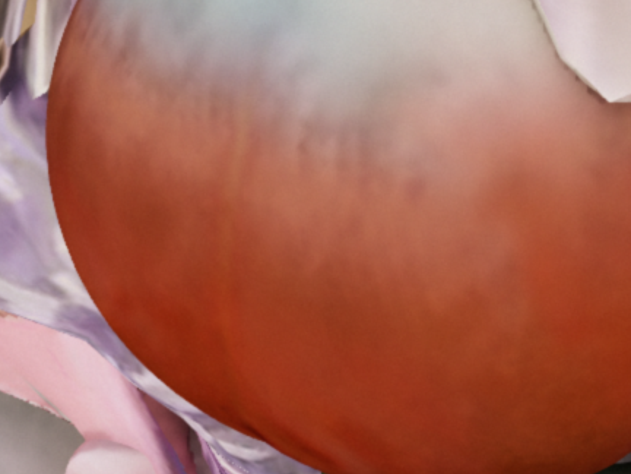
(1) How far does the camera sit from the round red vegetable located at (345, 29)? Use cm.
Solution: 5.5 cm.
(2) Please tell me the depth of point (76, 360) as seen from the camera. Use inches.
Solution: 7.2 in.
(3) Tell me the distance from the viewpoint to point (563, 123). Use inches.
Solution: 2.1 in.
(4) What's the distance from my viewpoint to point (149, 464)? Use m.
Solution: 0.185 m.
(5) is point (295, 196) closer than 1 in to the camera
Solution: No.
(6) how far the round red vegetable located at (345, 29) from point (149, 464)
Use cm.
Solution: 15.2 cm.
